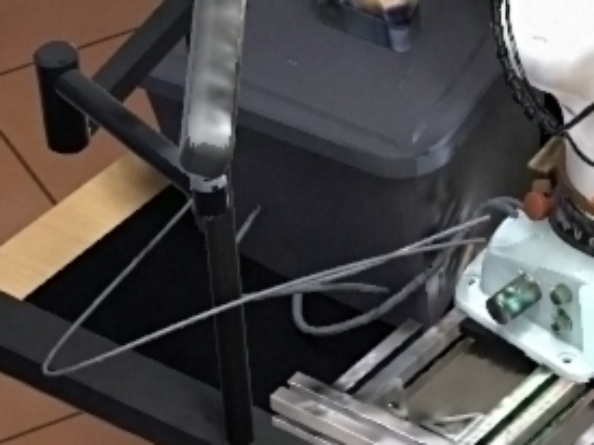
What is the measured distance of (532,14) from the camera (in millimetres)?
2586

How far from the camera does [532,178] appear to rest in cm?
282.6

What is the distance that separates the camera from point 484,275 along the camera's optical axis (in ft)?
9.452

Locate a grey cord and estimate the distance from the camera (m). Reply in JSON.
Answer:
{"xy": [389, 305], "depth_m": 2.850}

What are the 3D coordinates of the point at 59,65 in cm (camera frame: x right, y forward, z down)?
(-16.3, 237.7, -10.8)

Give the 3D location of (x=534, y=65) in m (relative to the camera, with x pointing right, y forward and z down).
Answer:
(0.179, 2.603, -0.118)

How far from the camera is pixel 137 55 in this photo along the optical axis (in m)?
2.482

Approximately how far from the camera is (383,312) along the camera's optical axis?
9.363ft

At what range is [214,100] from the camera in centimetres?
216.1

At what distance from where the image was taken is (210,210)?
2.260 m

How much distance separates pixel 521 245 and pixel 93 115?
1.932 feet

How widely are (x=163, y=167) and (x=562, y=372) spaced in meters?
0.629

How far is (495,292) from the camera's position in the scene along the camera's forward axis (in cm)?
288.0
